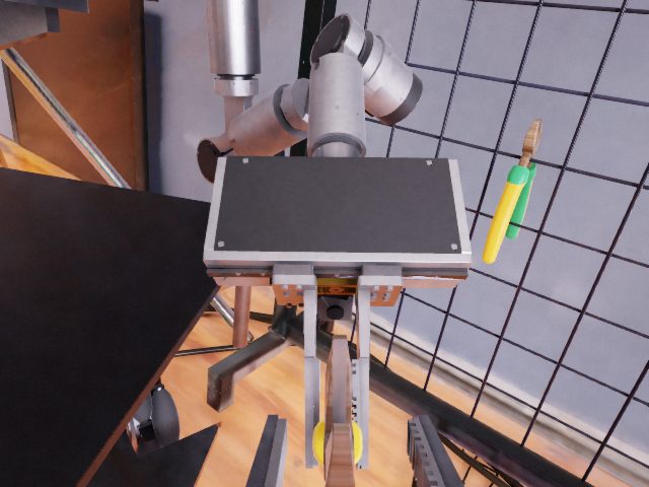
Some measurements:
Farther one, the chrome stand at x=90, y=148 or the black wire grid rack at x=484, y=447?
=> The chrome stand
What's the distance from my viewpoint to the spot at x=349, y=236?
=> 0.262 meters
Please report the distance between the lens and the spot at x=238, y=344.
=> 0.560 meters
